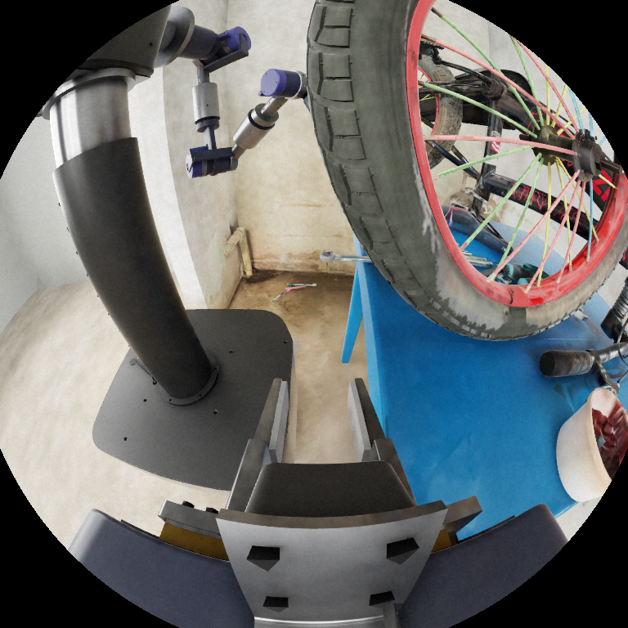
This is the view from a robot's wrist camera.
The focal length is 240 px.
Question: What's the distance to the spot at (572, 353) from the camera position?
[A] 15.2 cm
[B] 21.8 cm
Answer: A

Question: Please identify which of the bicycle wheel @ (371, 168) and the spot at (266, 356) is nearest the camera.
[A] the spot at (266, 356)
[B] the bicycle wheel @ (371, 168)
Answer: B

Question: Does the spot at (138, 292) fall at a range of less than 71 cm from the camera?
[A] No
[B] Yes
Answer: B

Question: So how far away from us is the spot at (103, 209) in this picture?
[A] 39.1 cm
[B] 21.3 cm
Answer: B

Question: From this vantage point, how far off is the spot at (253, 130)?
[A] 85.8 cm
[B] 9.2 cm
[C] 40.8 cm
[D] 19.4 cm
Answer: C

